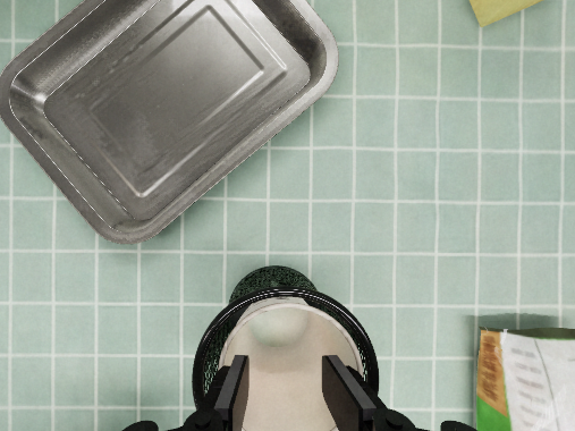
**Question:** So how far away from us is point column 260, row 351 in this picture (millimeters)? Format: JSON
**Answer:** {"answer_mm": 168}

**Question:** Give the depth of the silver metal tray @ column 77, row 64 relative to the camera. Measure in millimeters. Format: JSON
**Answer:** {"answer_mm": 191}

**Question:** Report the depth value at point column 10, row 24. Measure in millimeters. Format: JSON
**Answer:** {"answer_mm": 190}

